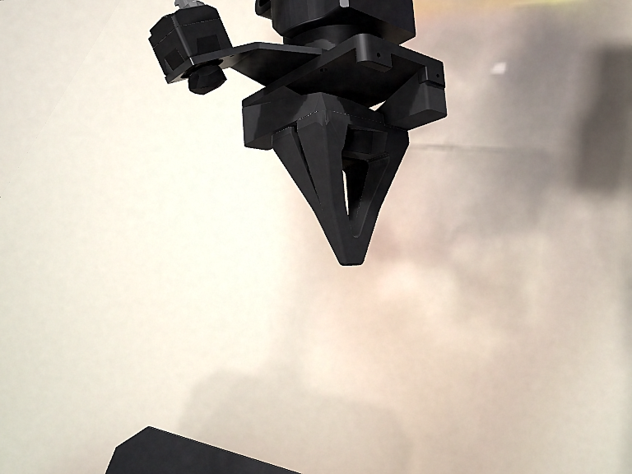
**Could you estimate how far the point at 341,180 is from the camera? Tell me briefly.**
28.0 centimetres or so.

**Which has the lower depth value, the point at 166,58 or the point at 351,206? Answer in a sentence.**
It looks like the point at 166,58 is nearer.

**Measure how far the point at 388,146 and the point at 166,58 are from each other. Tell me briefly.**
About 12.2 centimetres, straight-line.

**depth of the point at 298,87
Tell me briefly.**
29.1 centimetres or so.

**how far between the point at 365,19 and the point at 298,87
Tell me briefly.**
Estimated: 4.8 centimetres.

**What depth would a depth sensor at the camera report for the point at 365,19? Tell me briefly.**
Looks like 27.6 centimetres.

